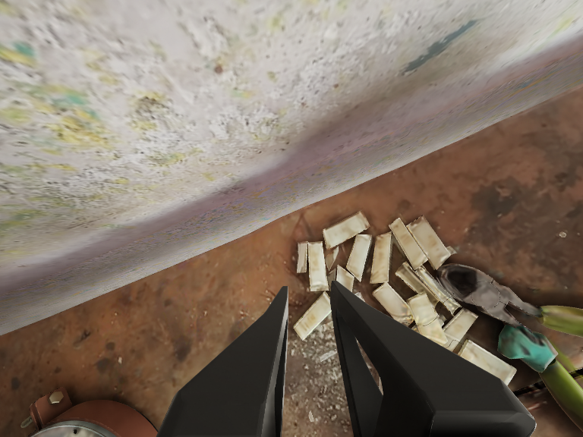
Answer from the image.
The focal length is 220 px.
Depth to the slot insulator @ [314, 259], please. 18.6 cm.
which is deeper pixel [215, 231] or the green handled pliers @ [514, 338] Pixel [215, 231].
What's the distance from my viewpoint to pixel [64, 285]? 41.4 cm.
